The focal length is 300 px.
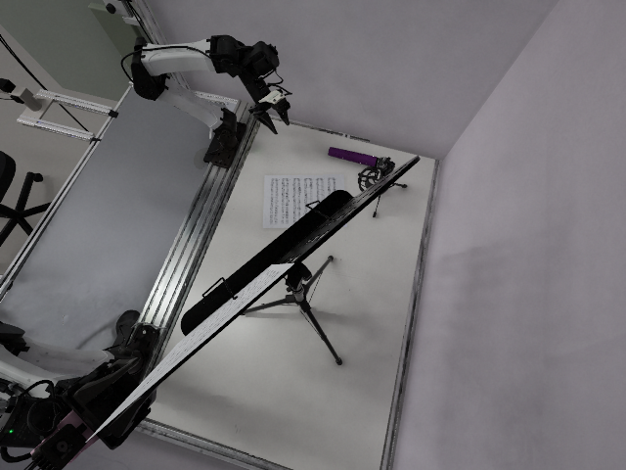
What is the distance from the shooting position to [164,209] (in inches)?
43.04

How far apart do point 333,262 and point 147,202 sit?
0.708 metres

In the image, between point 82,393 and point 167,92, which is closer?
point 82,393

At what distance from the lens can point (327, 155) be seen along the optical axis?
1.172 metres

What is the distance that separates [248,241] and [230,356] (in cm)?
37.4

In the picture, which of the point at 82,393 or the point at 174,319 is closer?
the point at 82,393

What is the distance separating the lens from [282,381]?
90.7 centimetres

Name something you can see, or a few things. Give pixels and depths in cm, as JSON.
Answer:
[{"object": "black music stand", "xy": [342, 201], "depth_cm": 60.6}, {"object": "black microphone tripod stand", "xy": [390, 168], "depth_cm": 93.1}]

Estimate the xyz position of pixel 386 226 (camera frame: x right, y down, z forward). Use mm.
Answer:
(262, -29, 1075)

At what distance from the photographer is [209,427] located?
0.867 metres

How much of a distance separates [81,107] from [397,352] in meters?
1.532

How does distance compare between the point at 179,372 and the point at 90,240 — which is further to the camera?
the point at 90,240

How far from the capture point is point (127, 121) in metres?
1.219

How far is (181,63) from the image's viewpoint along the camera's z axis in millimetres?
793

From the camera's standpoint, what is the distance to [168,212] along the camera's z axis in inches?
42.85

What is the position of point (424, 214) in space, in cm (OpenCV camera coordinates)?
(39.9, -7.2, 109.1)

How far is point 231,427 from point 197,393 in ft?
0.459

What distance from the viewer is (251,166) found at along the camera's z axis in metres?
1.152
